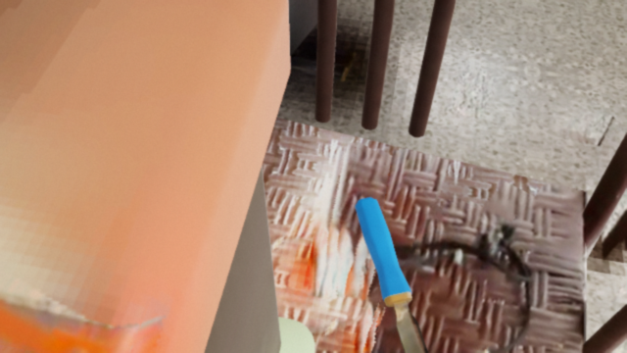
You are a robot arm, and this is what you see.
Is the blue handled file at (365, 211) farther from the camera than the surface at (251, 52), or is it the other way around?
the blue handled file at (365, 211)

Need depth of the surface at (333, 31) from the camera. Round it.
approximately 51 centimetres

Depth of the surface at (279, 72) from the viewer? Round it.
approximately 19 centimetres

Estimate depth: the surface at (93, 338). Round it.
approximately 10 centimetres

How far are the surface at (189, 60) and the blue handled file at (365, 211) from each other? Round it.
approximately 36 centimetres

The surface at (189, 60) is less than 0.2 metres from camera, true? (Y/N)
Y

